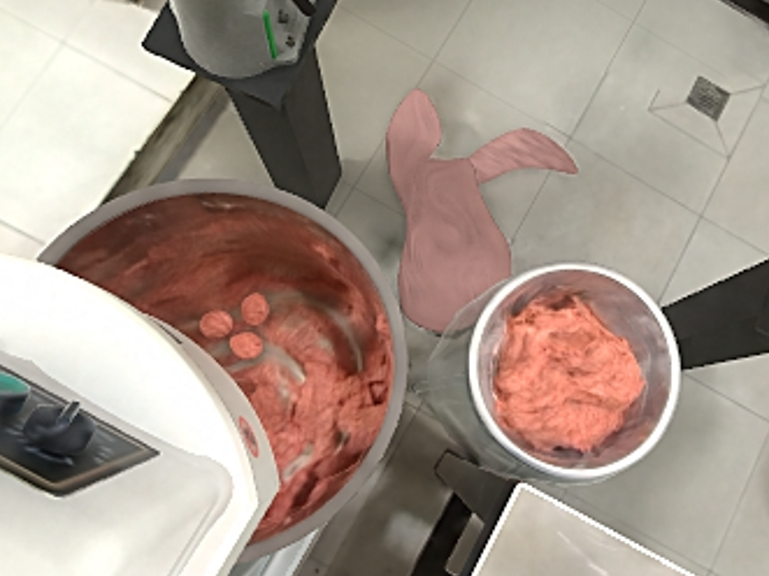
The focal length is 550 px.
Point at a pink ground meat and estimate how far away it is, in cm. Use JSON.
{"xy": [570, 368], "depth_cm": 76.5}
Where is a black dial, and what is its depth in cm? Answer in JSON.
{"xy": [61, 421], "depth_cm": 30.1}
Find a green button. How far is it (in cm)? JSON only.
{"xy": [5, 398], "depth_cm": 30.5}
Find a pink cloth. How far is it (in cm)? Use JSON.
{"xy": [442, 254], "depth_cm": 133.7}
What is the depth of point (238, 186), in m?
0.691
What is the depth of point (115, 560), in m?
0.264
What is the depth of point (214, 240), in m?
0.835
